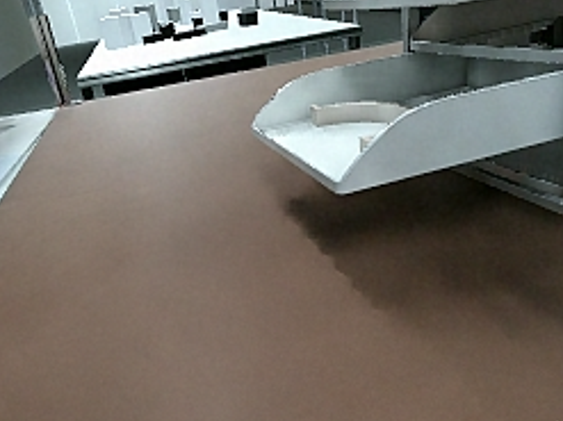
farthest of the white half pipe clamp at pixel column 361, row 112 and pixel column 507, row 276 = The white half pipe clamp at pixel column 361, row 112
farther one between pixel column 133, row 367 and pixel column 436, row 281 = Pixel column 436, row 281
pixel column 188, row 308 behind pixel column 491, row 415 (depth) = 13.5 cm
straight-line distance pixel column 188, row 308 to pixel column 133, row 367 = 8.0 cm
